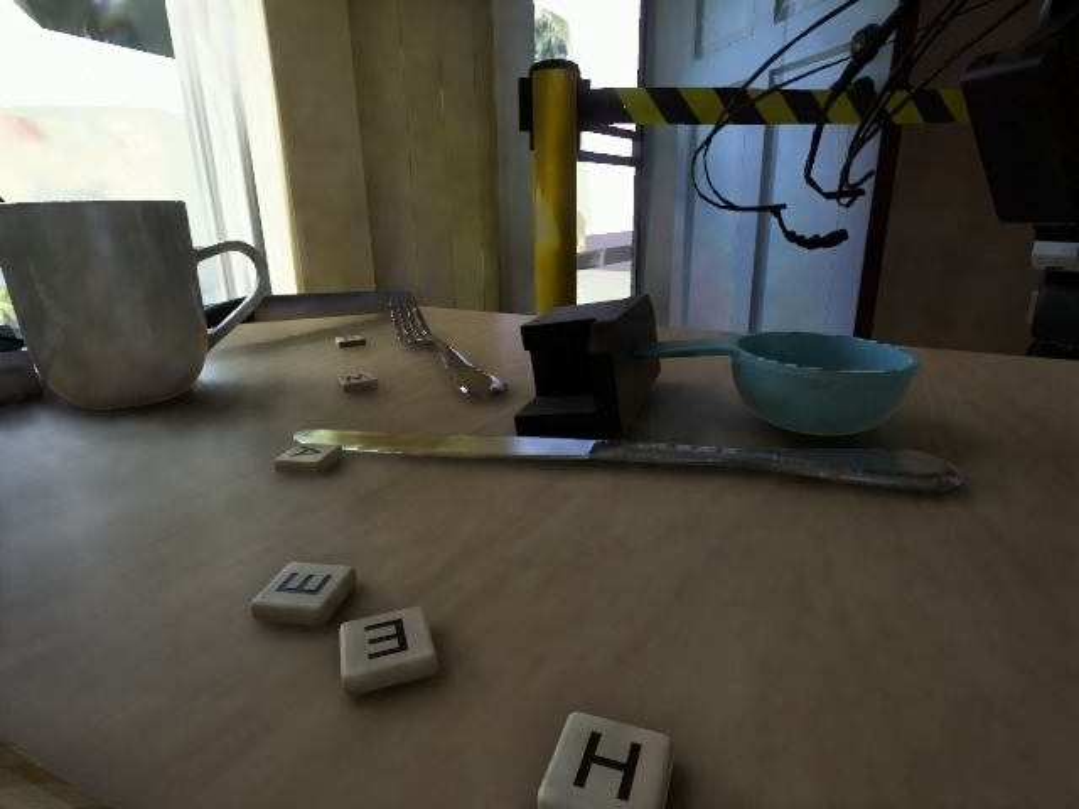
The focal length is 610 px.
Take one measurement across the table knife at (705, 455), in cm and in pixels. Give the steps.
Real size ≈ 24.8 cm
Edges: (306, 429), (960, 473)
Apparent size = √((960 − 306)² + (473 − 429)²) = 655 px
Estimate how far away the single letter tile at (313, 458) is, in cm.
21.3
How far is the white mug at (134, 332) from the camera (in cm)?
29.6
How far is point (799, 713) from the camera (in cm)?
11.5
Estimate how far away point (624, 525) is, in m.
0.184
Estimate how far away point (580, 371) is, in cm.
26.3
